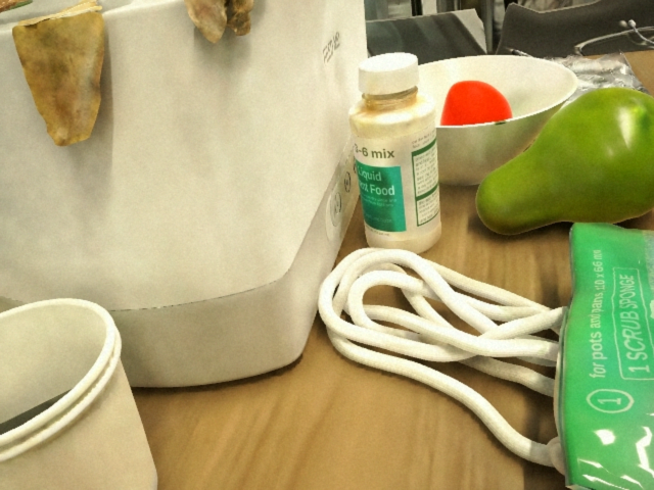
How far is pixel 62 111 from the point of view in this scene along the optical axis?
152 millimetres

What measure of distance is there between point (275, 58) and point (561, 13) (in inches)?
41.96

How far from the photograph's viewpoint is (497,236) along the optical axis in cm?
29.0

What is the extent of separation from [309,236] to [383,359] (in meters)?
0.059

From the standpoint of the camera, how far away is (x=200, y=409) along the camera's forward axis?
0.221 metres

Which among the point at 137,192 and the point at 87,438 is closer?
the point at 87,438

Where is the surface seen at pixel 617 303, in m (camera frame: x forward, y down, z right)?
(0.183, 0.019, 0.095)

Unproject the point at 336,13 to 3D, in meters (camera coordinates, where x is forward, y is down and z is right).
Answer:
(0.274, -0.114, 0.005)

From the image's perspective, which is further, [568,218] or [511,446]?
[568,218]

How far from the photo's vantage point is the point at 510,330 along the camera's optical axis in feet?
0.659

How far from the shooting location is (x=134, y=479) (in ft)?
0.571

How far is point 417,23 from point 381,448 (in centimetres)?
112.7

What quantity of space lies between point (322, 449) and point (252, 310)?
55 mm

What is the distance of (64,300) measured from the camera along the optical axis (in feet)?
0.593

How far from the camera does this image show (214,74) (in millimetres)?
159

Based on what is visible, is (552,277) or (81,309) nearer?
(81,309)

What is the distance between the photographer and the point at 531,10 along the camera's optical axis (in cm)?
112.5
